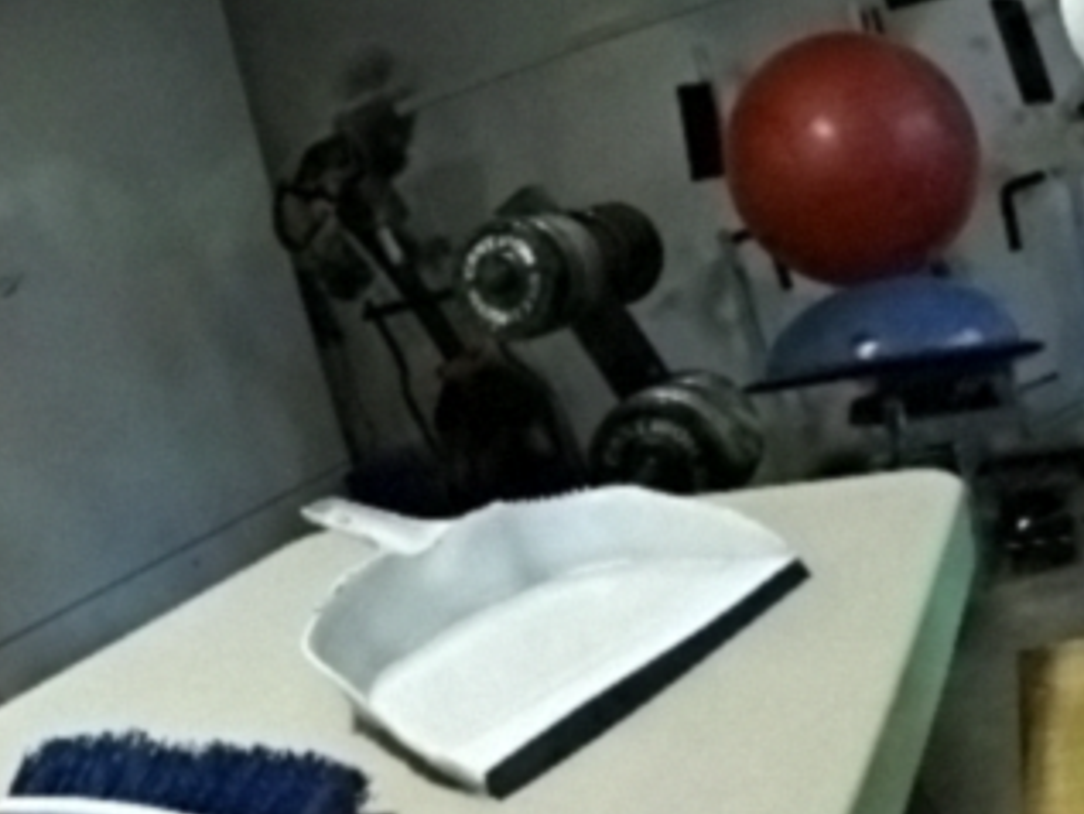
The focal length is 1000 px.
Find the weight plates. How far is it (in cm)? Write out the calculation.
Pixel: (552, 261)
Endpoints: (550, 212), (565, 327)
Size in the image = √((565 − 550)² + (327 − 212)²) = 116 px
Physical size ≈ 12.3 cm
Distance from the camera = focal length × physical size / size in the image = 1000 × 12.3 / 116 = 106.0 cm
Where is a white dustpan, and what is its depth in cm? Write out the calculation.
Pixel: (466, 665)
Endpoints: (304, 655), (735, 633)
Size in the image = √((735 − 304)² + (655 − 633)²) = 432 px
Physical size ≈ 22.0 cm
Distance from the camera = focal length × physical size / size in the image = 1000 × 22.0 / 432 = 50.9 cm
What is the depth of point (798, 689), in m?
0.410
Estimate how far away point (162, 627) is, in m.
0.757
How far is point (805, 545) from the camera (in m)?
0.570
